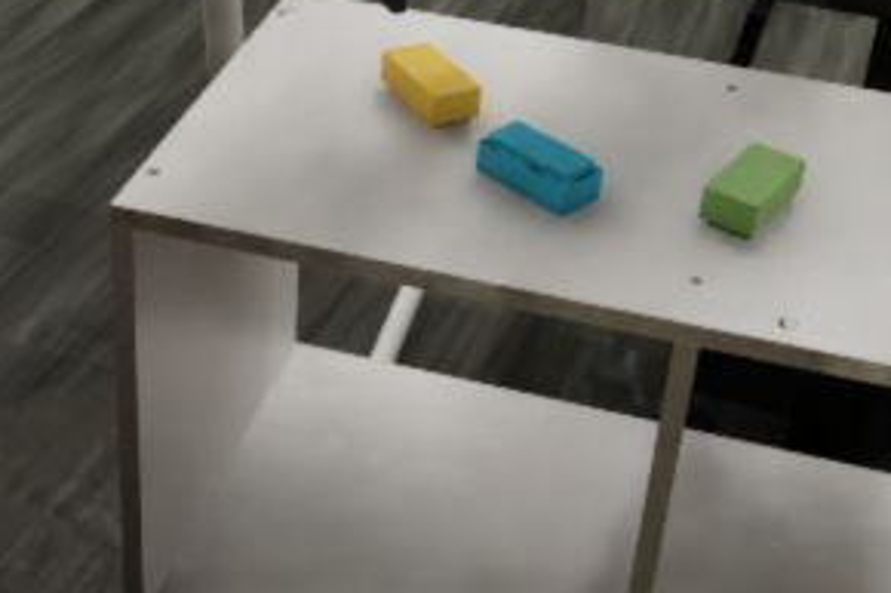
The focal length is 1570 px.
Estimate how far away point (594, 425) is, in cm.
115.9
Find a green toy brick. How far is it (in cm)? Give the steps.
Location: (729, 192)
Opposite edges: (728, 166), (777, 214)
Apparent size = sqrt((777 - 728)**2 + (214 - 166)**2) = 69 px
True size ~ 3.7 cm
Distance from the camera = focal length * true size / apparent size = 1570 * 3.7 / 69 = 84.2 cm
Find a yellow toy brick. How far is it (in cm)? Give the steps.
Location: (434, 102)
Opposite edges: (409, 107), (450, 61)
Apparent size = sqrt((450 - 409)**2 + (107 - 61)**2) = 62 px
True size ~ 3.8 cm
Distance from the camera = focal length * true size / apparent size = 1570 * 3.8 / 62 = 96.2 cm
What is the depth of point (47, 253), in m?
2.258
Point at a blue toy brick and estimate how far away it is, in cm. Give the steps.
Location: (533, 167)
Opposite edges: (479, 139), (598, 198)
Apparent size = sqrt((598 - 479)**2 + (198 - 139)**2) = 133 px
True size ~ 7.4 cm
Distance from the camera = focal length * true size / apparent size = 1570 * 7.4 / 133 = 87.4 cm
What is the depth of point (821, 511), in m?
1.096
